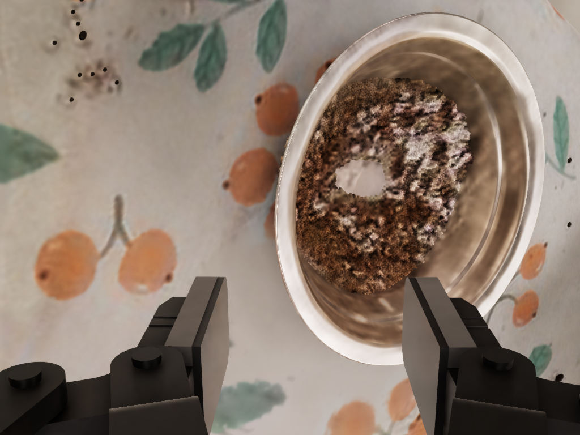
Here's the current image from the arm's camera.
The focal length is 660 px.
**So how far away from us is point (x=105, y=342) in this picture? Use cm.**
24.2 cm

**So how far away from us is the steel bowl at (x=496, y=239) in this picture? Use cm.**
28.9 cm

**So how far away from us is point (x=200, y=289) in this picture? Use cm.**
14.3 cm

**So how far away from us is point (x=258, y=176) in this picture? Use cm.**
26.1 cm

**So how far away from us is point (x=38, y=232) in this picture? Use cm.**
22.0 cm

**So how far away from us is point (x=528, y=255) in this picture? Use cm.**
36.5 cm

